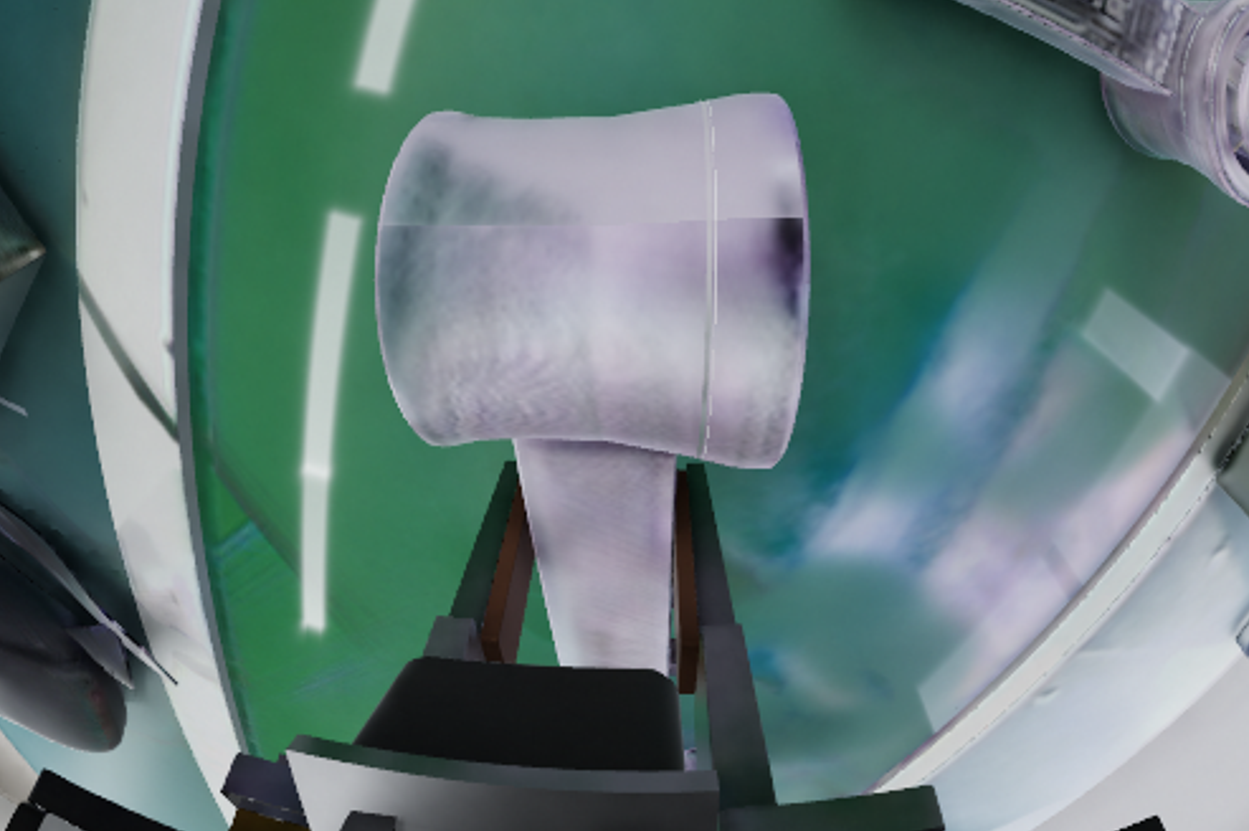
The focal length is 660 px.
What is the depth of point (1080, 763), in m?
0.40
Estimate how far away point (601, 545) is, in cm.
12.1
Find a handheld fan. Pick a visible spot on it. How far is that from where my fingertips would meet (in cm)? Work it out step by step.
Where the fingertips would meet: at (604, 494), depth ≈ 13.9 cm
Handheld fan: at (581, 277), depth ≈ 7.9 cm
Forward = object depth − fingertip depth = 7.9 − 13.9 = -6.0 cm
Right of the fingertips ≈ 0.1 cm
Down from the fingertips ≈ -4.1 cm
Distance = √(forward² + right² + down²) = √((-6.0)² + 0.1² + (-4.1)²) = 7.3 cm
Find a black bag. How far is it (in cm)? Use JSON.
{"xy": [8, 659], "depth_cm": 18.8}
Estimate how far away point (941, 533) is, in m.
0.24
